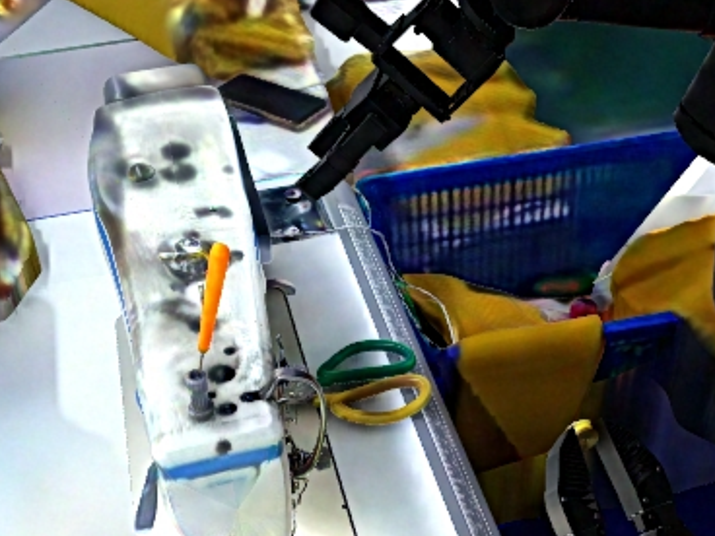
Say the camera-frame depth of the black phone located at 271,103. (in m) 1.53 m
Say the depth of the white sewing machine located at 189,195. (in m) 0.95 m
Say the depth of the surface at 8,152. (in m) 1.49 m
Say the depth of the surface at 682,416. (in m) 1.36 m
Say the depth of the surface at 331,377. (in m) 1.08 m
